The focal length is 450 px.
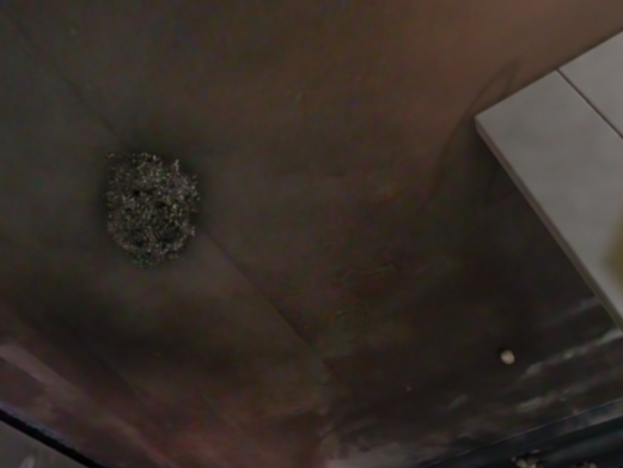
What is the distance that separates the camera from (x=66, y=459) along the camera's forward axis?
381mm

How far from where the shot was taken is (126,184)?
0.790 feet

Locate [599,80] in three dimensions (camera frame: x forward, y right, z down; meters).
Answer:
(0.228, 0.137, -0.072)

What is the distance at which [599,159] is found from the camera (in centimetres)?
21.2

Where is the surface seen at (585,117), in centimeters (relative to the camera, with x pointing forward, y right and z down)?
(22.3, 12.9, -5.4)

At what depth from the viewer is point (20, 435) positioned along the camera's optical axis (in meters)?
0.356

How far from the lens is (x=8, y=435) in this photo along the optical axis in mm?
348

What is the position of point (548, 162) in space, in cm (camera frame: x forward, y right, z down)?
(22.2, 11.2, -3.3)

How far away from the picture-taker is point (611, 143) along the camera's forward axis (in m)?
0.213

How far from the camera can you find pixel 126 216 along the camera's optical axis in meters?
0.248

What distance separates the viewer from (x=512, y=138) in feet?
0.771

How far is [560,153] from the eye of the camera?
221 mm
